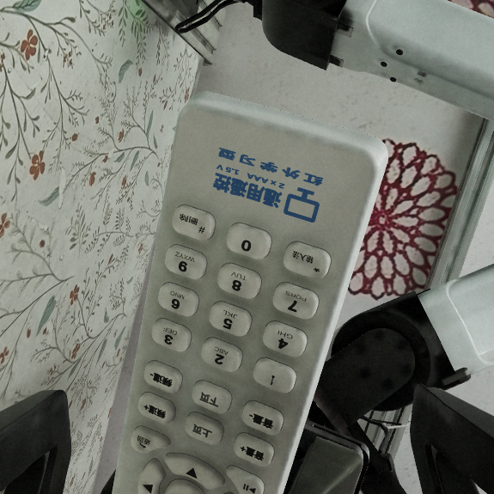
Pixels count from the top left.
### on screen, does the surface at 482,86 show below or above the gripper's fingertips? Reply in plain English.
The surface at 482,86 appears above the gripper's fingertips in the photo.

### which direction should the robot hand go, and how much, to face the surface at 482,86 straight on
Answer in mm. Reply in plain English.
Depth aside, aligning with the surface at 482,86 needs a move of 165 millimetres right and 50 millimetres up.

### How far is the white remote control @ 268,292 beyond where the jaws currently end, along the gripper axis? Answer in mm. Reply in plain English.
Along the gripper's pointing direction, the white remote control @ 268,292 lies ahead of the fingertips by 19 millimetres.

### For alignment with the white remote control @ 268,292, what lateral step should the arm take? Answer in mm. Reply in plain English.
Measured left/right from the fingertips, the white remote control @ 268,292 sits 7 millimetres right.

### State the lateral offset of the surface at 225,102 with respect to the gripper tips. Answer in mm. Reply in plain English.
Seen from the wrist camera, the surface at 225,102 is offset from the fingertips by 3 millimetres left.

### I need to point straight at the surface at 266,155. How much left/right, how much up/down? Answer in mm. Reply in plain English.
For the TCP to aim directly at the surface at 266,155, the required in-plane correction is 6 millimetres right and 56 millimetres up.

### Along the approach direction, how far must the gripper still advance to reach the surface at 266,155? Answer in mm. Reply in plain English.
Counting only the direction the gripper points, the surface at 266,155 is ahead of the jaw tips by 21 millimetres.

